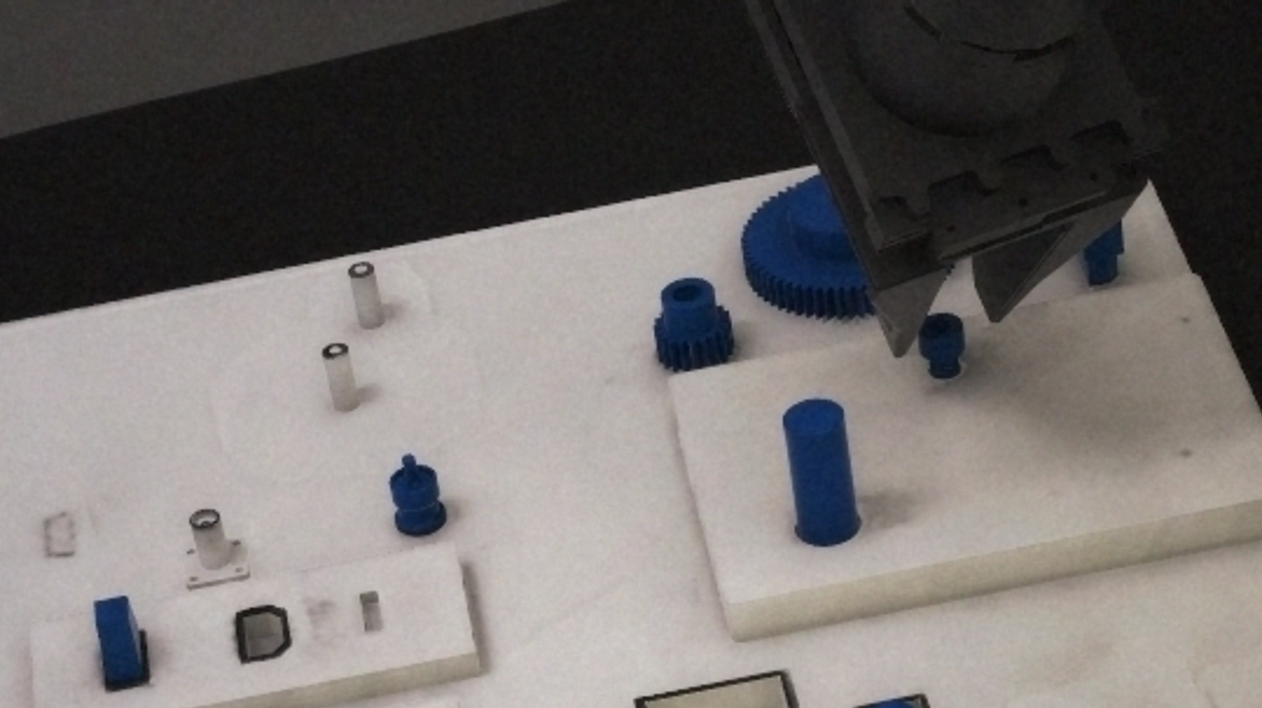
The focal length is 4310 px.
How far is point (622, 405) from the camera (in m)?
1.204
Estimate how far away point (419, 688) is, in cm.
111.8
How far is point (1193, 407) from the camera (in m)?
1.145
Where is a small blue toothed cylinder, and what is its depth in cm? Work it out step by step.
Pixel: (699, 316)
Edges: (654, 330), (728, 317)
Apparent size = √((728 − 654)² + (330 − 317)²) = 75 px
Physical size ≈ 2.1 cm
Distance from the camera = focal length × physical size / apparent size = 4310 × 2.1 / 75 = 120.7 cm
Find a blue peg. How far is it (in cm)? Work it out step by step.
Pixel: (826, 526)
Edges: (810, 399), (831, 546)
Apparent size = √((831 − 810)² + (546 − 399)²) = 148 px
Physical size ≈ 4.0 cm
Distance from the camera = focal length × physical size / apparent size = 4310 × 4.0 / 148 = 116.5 cm
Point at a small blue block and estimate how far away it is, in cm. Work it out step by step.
Pixel: (118, 660)
Edges: (111, 598), (128, 681)
Apparent size = √((128 − 111)² + (681 − 598)²) = 85 px
Physical size ≈ 2.2 cm
Distance from the camera = focal length × physical size / apparent size = 4310 × 2.2 / 85 = 111.6 cm
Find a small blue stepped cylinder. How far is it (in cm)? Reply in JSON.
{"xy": [938, 337], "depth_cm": 116.0}
